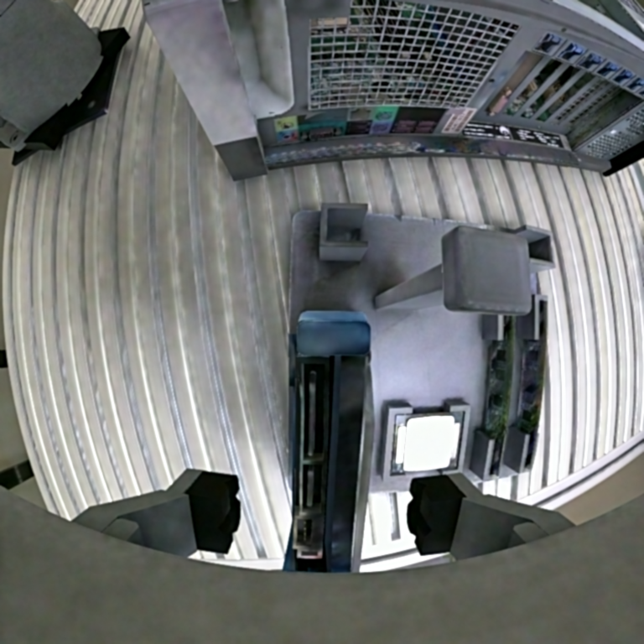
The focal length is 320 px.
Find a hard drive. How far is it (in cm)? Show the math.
Position in the image: (318, 374)
Edges: (292, 441), (373, 443)
Apparent span = sqrt((373 - 292)^2 + (443 - 441)^2) = 81 px
Actual span ≈ 2.1 cm
Depth = focal length * actual span / apparent span = 320 * 2.1 / 81 = 8.3 cm
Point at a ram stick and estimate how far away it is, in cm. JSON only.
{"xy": [532, 383], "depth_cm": 21.0}
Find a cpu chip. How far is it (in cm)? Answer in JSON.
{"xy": [431, 449], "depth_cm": 21.1}
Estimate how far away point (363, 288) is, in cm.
22.7
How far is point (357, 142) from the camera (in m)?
0.216
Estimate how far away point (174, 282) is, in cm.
23.1
